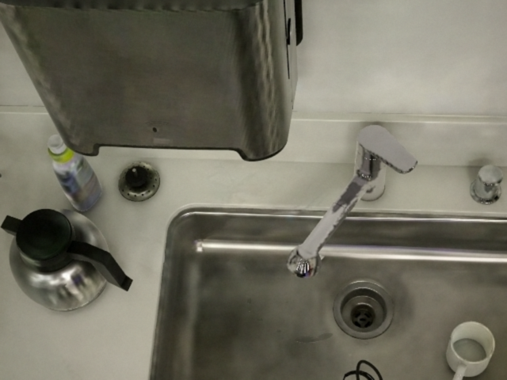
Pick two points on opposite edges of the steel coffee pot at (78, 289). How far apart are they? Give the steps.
Real size: about 16.2 cm
Opposite edges: (12, 273), (104, 239)
Size in pixels = sqrt((104 - 12)^2 + (273 - 239)^2) = 98 px
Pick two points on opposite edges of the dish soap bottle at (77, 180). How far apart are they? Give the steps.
Real size: about 6.8 cm
Opposite edges: (62, 189), (94, 172)
Size in pixels = sqrt((94 - 62)^2 + (189 - 172)^2) = 36 px
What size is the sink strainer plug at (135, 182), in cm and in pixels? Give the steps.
Real size: about 7.7 cm
Opposite edges: (118, 182), (159, 182)
Size in pixels = 159 - 118 = 41 px
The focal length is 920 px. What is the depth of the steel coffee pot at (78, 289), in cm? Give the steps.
Depth = focal length * real size / size in pixels = 920 * 16.2 / 98 = 152.1 cm
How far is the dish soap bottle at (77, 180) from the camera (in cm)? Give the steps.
Depth = focal length * real size / size in pixels = 920 * 6.8 / 36 = 173.8 cm
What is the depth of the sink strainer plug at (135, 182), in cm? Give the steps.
Depth = focal length * real size / size in pixels = 920 * 7.7 / 41 = 172.8 cm
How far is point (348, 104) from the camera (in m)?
1.560
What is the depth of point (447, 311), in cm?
171.5
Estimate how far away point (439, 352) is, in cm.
168.1
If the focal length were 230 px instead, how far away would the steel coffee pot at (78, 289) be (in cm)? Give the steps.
Depth = focal length * real size / size in pixels = 230 * 16.2 / 98 = 38.0 cm
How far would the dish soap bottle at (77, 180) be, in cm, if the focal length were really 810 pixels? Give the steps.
Depth = focal length * real size / size in pixels = 810 * 6.8 / 36 = 153.0 cm
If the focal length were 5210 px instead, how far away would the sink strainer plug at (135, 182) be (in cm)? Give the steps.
Depth = focal length * real size / size in pixels = 5210 * 7.7 / 41 = 978.5 cm
